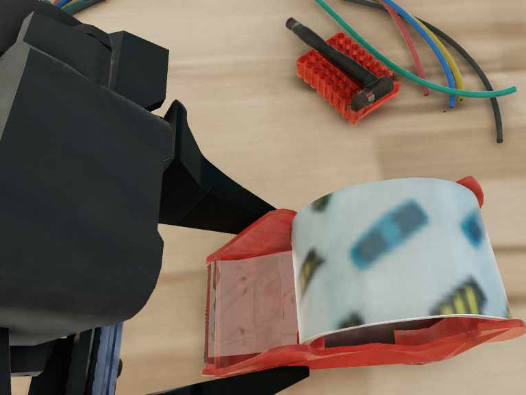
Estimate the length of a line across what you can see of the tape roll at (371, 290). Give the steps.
Physical span ~ 13.0 cm
Edges: (207, 284), (497, 266)
Apparent span = sqrt((497 - 207)**2 + (284 - 266)**2) = 291 px
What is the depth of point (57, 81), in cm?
7.0
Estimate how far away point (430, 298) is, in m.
0.125
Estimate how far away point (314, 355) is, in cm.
15.6
